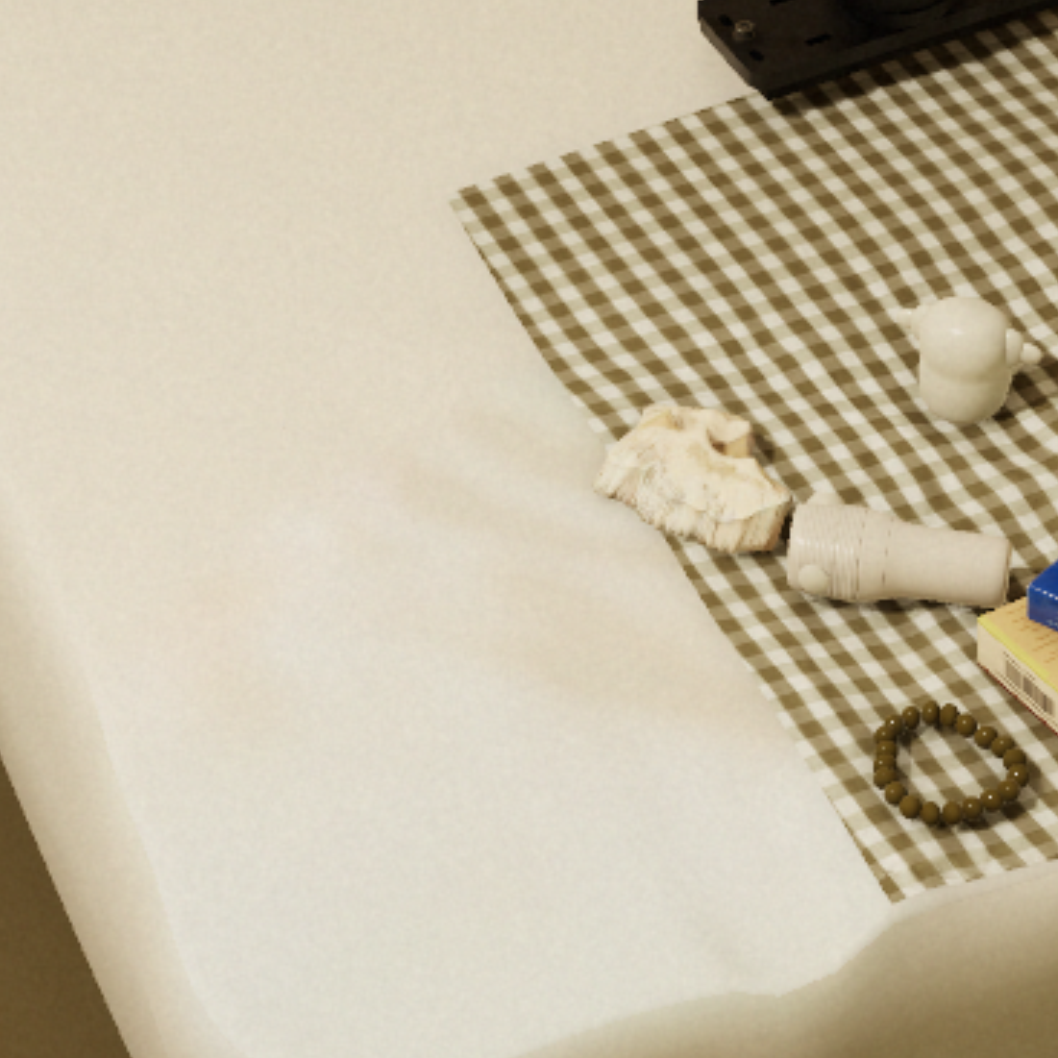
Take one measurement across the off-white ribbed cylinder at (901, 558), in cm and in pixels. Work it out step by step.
Physical size ≈ 10.3 cm
Edge pixels: (790, 536), (1008, 580)
Size in pixels = √((1008 - 790)² + (580 - 536)²) = 222 px
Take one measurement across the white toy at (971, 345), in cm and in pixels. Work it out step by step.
Physical size ≈ 6.2 cm
Edge pixels: (957, 297), (993, 414)
Size in pixels = √((993 - 957)² + (414 - 297)²) = 122 px
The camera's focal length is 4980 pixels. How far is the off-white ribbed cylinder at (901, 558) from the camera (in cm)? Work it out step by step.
Depth = focal length · physical size / size in pixels = 4980 · 10.3 / 222 = 231.1 cm
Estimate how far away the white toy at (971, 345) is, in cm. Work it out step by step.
Depth = focal length · physical size / size in pixels = 4980 · 6.2 / 122 = 253.1 cm
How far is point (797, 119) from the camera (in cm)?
259.7
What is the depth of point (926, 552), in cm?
229.6
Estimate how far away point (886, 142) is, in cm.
258.0
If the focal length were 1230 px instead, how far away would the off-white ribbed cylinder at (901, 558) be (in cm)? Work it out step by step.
Depth = focal length · physical size / size in pixels = 1230 · 10.3 / 222 = 57.1 cm
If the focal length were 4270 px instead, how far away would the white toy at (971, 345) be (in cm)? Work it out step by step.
Depth = focal length · physical size / size in pixels = 4270 · 6.2 / 122 = 217.0 cm
